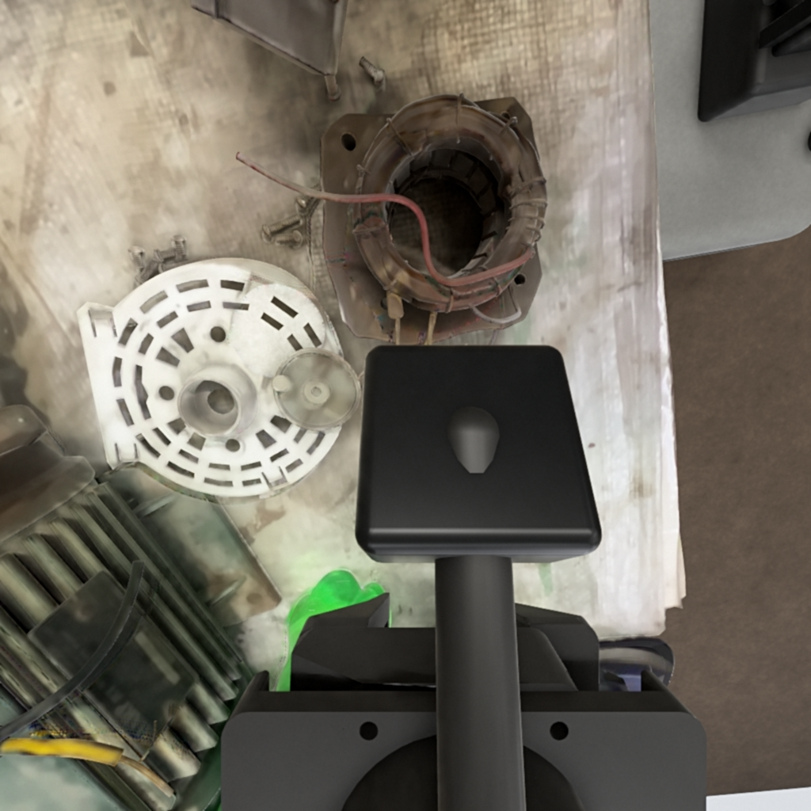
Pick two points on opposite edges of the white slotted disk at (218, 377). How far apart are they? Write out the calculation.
Real size ≈ 12.5 cm
Opposite edges: (195, 263), (243, 495)
Size in the image = √((243 − 195)² + (495 − 263)²) = 237 px
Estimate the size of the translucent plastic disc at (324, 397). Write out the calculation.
Real size ≈ 4.4 cm
Opposite edges: (285, 358), (347, 420)
Size in the image = √((347 − 285)² + (420 − 358)²) = 88 px
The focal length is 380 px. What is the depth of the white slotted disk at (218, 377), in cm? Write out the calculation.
Depth = focal length × real size / size in the image = 380 × 12.5 / 237 = 20.0 cm
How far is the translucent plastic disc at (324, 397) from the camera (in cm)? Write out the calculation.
Depth = focal length × real size / size in the image = 380 × 4.4 / 88 = 19.0 cm
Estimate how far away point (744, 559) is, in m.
0.93
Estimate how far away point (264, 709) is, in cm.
8.0
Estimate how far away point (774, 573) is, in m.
0.94
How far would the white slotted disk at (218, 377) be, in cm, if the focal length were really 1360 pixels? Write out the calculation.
Depth = focal length × real size / size in the image = 1360 × 12.5 / 237 = 71.7 cm
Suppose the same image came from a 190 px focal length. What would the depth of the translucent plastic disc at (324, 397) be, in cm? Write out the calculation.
Depth = focal length × real size / size in the image = 190 × 4.4 / 88 = 9.5 cm
